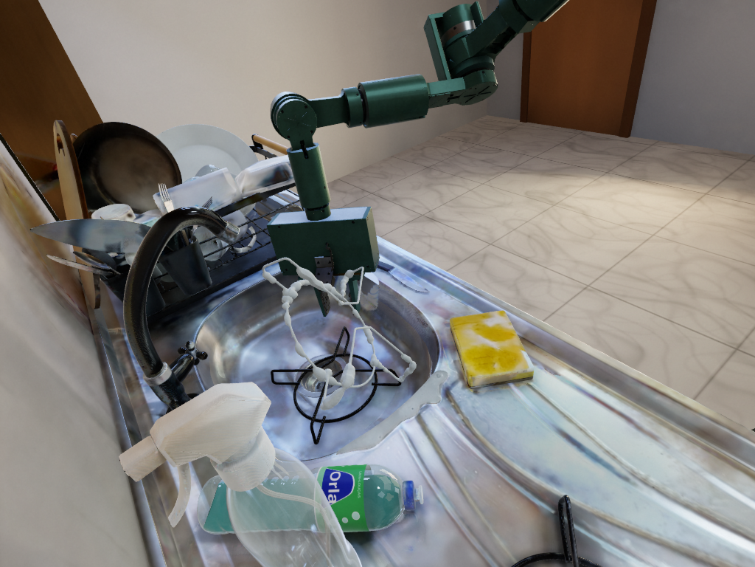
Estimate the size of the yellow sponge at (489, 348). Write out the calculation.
Actual size ~ 8.2 cm
Opposite edges: (457, 354), (521, 343)
Size in pixels = sqrt((521 - 457)**2 + (354 - 343)**2) = 65 px
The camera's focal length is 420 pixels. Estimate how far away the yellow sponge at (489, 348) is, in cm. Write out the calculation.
Depth = focal length * actual size / size in pixels = 420 * 8.2 / 65 = 53.0 cm
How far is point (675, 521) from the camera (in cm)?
36.5
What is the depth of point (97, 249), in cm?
56.5
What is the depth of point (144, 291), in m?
0.46
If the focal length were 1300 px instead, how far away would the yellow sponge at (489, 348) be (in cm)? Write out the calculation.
Depth = focal length * actual size / size in pixels = 1300 * 8.2 / 65 = 164.0 cm
